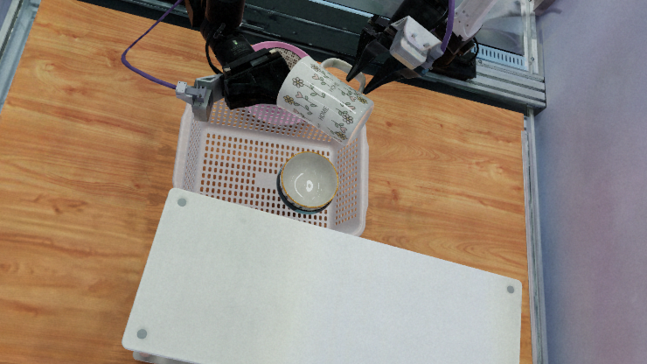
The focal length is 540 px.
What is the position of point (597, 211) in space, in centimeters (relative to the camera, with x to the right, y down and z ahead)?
(56.2, 6.0, 111.7)

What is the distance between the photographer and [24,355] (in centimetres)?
87.0

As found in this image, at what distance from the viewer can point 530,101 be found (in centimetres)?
135.6

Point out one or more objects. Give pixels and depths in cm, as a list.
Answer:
- white plastic bin (266, 181): 108.2 cm
- bowl (296, 208): 101.5 cm
- white mug (335, 115): 76.1 cm

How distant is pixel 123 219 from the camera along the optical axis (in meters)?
0.985

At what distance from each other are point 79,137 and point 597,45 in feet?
3.645

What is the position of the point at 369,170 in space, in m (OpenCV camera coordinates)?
(0.098, -0.025, 1.163)

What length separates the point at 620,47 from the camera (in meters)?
1.145

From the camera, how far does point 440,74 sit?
131.0cm

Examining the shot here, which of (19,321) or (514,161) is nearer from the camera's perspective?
(19,321)

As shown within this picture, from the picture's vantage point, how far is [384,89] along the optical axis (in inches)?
49.05

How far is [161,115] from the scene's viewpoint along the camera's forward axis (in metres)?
1.073

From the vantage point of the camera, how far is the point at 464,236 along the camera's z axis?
1.174 metres

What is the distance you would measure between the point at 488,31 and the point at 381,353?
0.989 metres

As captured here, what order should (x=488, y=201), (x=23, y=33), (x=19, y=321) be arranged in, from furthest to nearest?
(x=488, y=201) → (x=23, y=33) → (x=19, y=321)

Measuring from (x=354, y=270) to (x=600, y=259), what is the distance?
2.081 ft

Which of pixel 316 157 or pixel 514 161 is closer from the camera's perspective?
pixel 316 157

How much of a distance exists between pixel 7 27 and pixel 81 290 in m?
0.565
